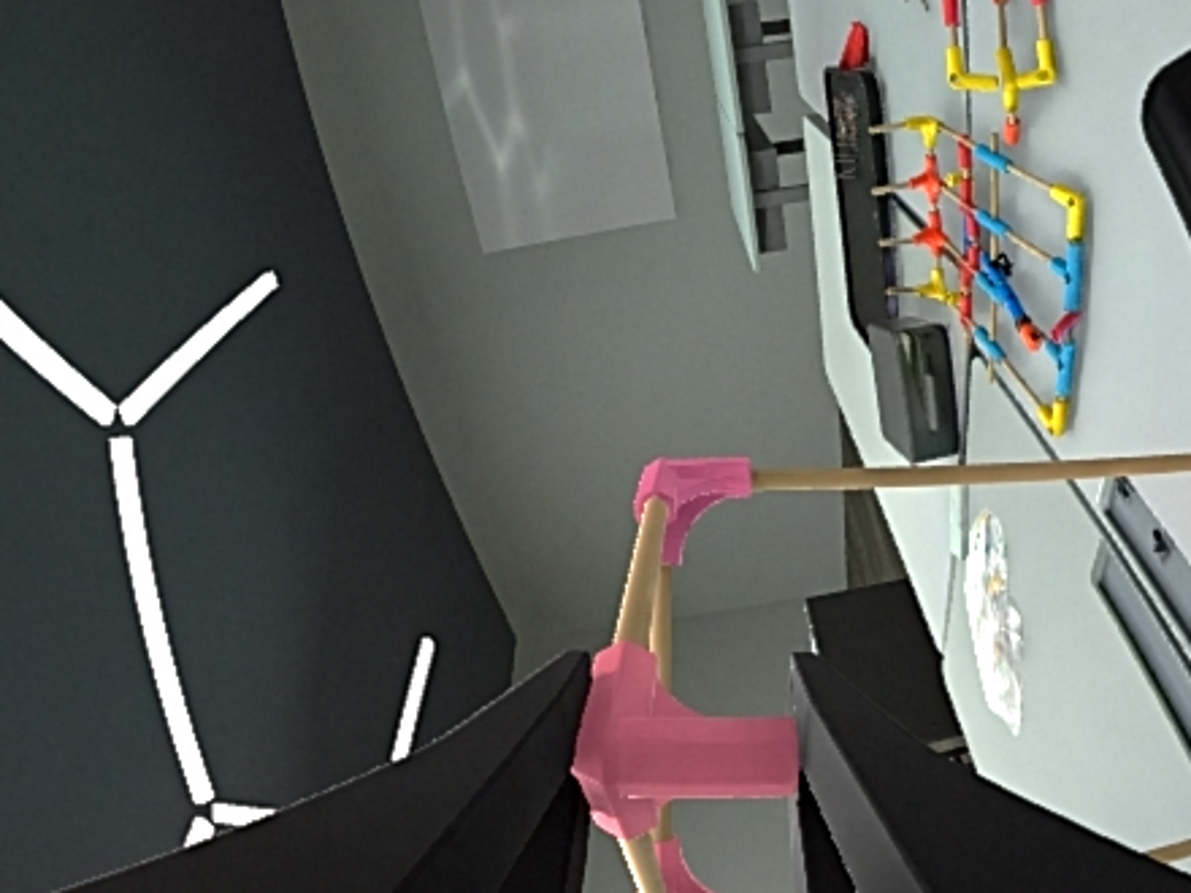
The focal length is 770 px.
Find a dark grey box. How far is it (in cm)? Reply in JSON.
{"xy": [921, 380], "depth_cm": 67.1}
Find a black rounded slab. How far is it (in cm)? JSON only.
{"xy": [870, 293], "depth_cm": 90.5}
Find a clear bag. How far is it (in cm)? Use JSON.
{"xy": [1002, 677], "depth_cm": 60.8}
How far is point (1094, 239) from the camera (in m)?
0.38
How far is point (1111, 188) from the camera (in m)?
0.35
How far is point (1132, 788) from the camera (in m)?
0.38
